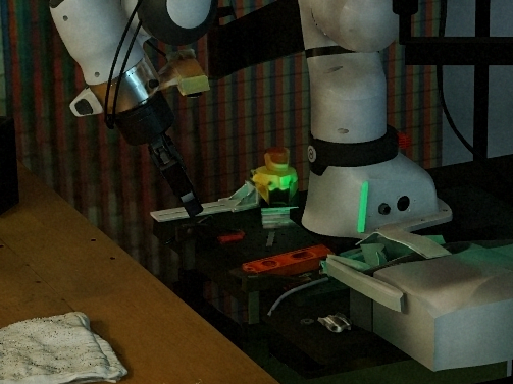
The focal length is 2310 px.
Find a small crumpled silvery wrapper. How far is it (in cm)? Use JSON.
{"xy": [337, 324], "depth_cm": 315.7}
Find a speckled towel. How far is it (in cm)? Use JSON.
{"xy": [26, 359], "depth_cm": 292.0}
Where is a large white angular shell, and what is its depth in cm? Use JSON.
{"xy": [403, 273], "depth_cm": 309.1}
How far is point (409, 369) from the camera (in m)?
3.404
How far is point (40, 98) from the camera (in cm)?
410.2
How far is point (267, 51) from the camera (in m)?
3.738
